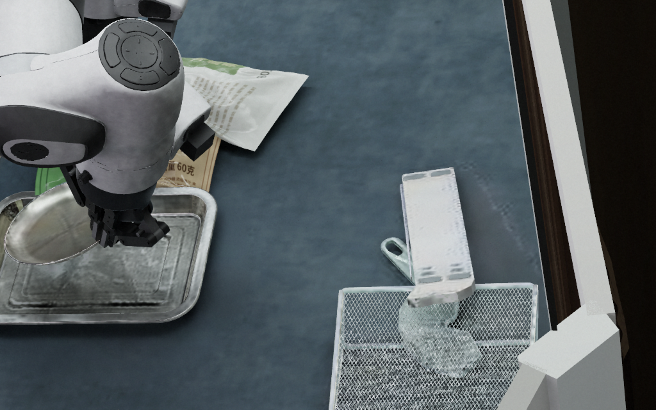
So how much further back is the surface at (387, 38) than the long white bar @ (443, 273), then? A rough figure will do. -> My estimate is 0.4 m.
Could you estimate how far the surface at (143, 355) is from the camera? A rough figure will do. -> 2.2 m, roughly.
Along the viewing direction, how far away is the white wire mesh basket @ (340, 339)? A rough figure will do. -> Depth: 2.1 m.
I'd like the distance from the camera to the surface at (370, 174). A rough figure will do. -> Estimated at 2.3 m.
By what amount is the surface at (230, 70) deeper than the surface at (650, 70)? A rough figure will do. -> 0.7 m more distance.
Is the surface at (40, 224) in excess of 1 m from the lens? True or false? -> True
